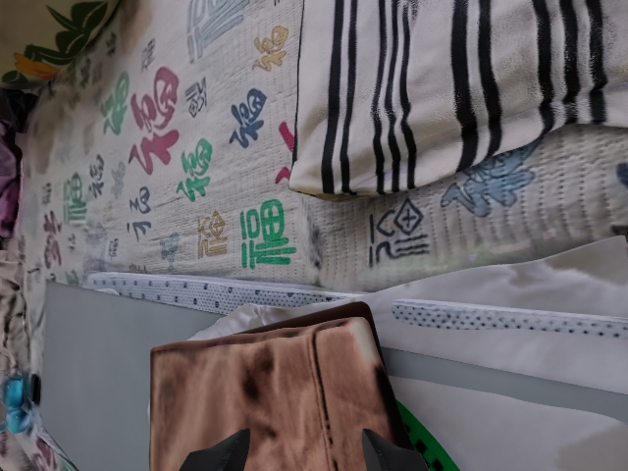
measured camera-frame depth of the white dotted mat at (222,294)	515 millimetres
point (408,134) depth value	327 millimetres
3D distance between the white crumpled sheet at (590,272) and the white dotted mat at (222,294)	411 millimetres
